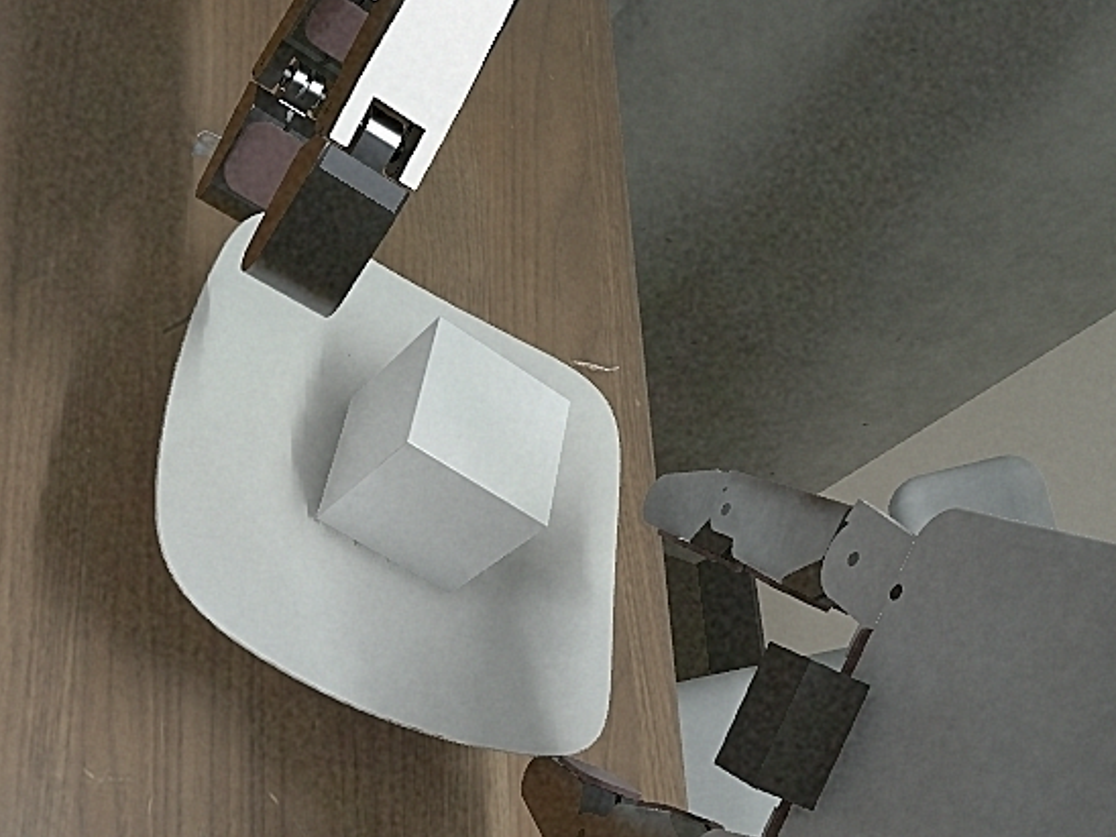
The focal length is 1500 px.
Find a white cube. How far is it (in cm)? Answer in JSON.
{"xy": [493, 447], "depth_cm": 56.6}
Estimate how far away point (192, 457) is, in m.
0.555
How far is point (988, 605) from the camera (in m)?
0.402
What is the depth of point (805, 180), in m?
1.470
